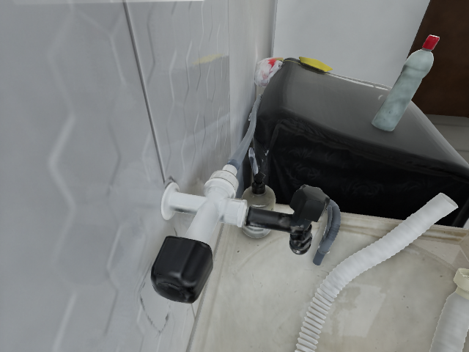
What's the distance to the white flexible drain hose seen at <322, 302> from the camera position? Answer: 539 mm.
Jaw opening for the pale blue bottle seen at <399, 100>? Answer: 55 mm.
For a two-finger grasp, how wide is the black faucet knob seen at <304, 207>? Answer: 28 mm.
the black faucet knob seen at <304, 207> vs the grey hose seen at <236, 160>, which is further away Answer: The grey hose.
